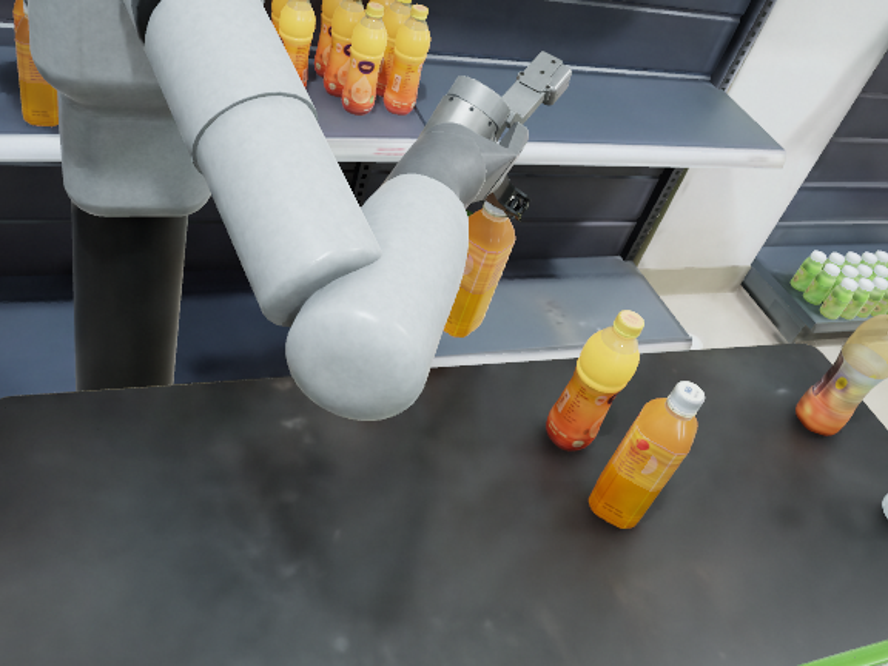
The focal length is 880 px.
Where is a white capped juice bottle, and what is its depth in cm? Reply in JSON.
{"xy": [662, 438], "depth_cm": 93.2}
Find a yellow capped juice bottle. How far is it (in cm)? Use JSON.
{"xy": [602, 384], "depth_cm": 101.7}
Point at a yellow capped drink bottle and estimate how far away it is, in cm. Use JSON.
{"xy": [882, 350], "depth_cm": 112.4}
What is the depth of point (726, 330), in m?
2.665
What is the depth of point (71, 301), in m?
1.982
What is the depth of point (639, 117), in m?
1.962
